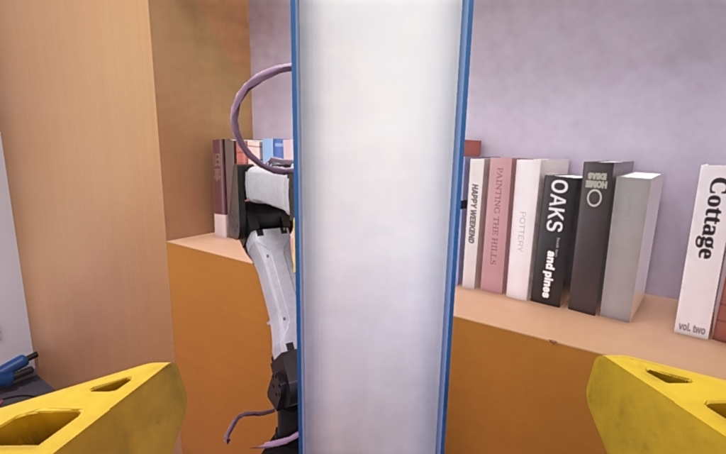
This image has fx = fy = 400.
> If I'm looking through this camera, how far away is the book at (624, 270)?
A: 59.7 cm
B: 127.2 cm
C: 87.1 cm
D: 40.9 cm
A
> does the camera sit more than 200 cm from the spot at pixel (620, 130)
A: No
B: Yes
A
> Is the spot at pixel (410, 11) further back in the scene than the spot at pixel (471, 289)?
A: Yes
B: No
B
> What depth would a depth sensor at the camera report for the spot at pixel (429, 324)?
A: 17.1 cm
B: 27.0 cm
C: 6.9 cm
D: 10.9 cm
D
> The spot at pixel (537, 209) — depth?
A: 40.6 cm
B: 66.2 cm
B
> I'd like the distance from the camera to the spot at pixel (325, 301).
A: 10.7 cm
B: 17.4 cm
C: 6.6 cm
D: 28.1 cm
A
